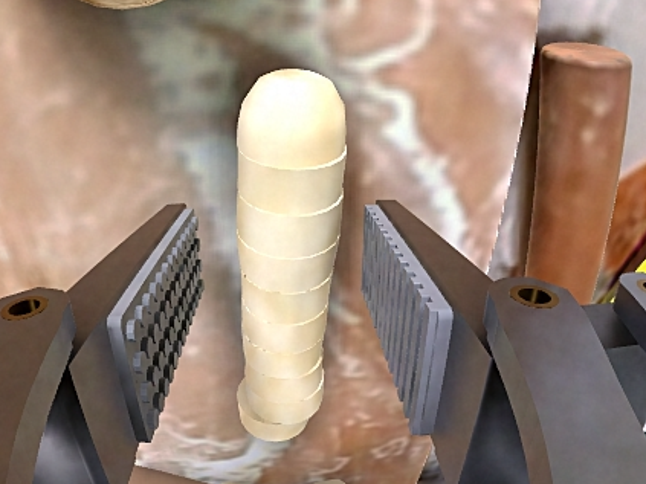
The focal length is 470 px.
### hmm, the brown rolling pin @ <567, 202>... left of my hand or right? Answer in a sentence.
To grasp the brown rolling pin @ <567, 202>, the jaws have to slide right.

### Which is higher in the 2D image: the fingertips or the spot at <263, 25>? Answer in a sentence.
In the 2D image, the spot at <263, 25> appears higher than the fingertips.

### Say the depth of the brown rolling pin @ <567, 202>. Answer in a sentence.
Seen from the camera, the brown rolling pin @ <567, 202> lies at a depth of 131 millimetres.

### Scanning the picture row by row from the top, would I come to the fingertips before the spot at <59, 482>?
Yes.

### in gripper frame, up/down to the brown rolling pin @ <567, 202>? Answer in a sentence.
Looking through the wrist camera, the vertical separation between the gripper's forward line and the brown rolling pin @ <567, 202> is 7 millimetres up.

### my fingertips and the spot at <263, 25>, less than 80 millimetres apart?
yes

